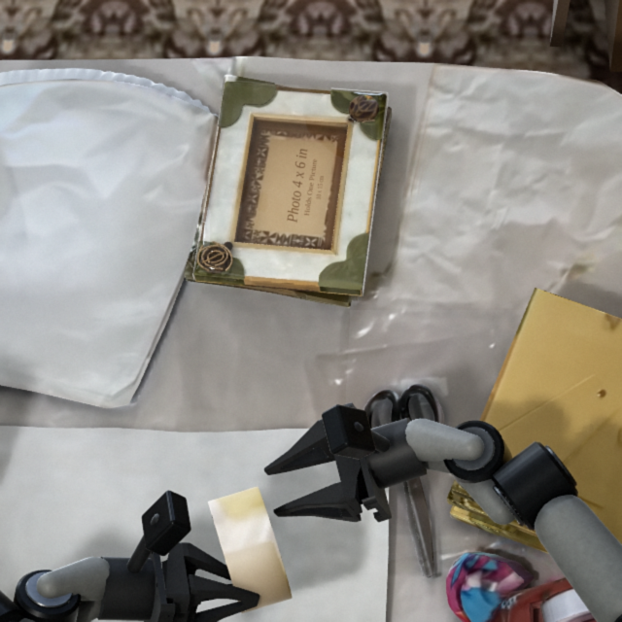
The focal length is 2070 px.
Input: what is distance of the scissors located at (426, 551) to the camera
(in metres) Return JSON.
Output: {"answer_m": 2.13}
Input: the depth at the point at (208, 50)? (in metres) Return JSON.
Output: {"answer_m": 2.96}
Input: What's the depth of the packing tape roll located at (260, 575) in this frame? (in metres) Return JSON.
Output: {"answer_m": 1.89}
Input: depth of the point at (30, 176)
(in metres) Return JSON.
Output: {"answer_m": 2.26}
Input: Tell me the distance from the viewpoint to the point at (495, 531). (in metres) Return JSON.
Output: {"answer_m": 2.12}
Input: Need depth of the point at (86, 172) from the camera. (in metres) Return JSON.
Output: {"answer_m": 2.27}
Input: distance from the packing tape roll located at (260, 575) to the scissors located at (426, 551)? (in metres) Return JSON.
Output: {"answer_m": 0.28}
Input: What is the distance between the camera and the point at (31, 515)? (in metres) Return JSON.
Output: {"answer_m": 2.18}
